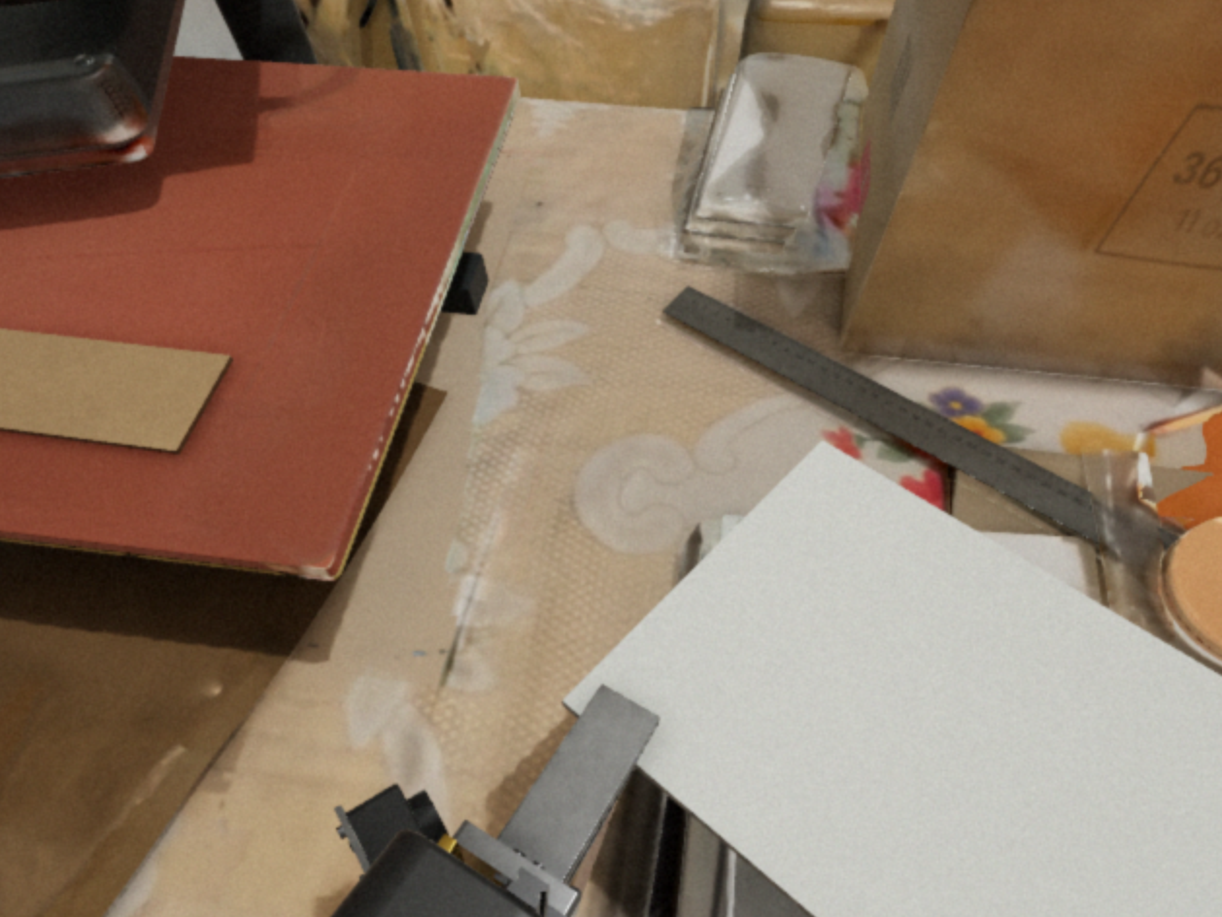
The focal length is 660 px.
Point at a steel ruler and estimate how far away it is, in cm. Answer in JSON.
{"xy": [776, 344], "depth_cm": 47.5}
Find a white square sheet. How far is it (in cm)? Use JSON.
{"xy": [1098, 780], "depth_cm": 23.9}
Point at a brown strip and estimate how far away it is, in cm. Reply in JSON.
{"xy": [154, 407], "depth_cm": 33.2}
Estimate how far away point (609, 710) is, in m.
0.226
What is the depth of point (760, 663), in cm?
25.1
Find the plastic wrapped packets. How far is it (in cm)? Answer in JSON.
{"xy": [799, 197], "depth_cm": 49.4}
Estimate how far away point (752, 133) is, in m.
0.538
